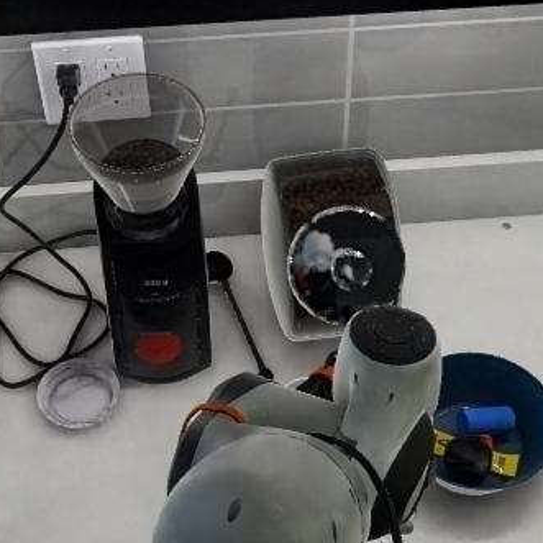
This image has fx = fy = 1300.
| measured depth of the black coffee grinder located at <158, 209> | 1.34 m. |
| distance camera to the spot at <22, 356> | 1.52 m. |
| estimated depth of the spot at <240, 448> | 0.71 m. |
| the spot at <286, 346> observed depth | 1.53 m. |
